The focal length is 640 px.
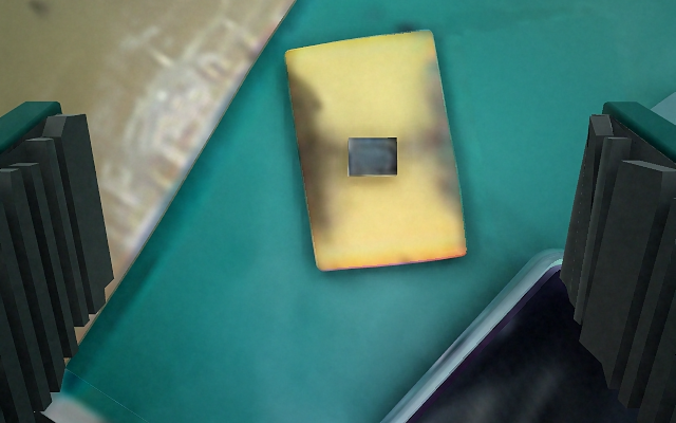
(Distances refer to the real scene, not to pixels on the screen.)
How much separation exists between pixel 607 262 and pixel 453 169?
4.33 inches

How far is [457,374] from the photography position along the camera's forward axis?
16.0 centimetres

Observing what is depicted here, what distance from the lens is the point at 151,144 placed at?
0.176 meters

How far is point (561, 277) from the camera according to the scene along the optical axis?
0.279 ft

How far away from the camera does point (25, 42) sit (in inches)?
6.96

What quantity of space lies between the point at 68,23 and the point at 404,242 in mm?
111

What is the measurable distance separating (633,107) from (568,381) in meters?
0.101

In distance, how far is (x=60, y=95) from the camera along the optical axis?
0.176 metres

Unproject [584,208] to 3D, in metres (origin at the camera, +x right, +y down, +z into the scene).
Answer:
(0.029, 0.000, 0.075)

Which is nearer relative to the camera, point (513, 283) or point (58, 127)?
point (58, 127)

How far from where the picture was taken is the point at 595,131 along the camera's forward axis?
0.070m

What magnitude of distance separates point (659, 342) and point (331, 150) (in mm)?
124

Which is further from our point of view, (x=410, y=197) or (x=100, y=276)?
(x=410, y=197)

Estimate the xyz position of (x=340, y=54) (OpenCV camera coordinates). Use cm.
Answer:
(0.1, -4.4, 17.7)

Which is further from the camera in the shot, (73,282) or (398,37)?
(398,37)

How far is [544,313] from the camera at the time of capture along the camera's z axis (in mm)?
156

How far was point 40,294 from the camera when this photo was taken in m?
0.062
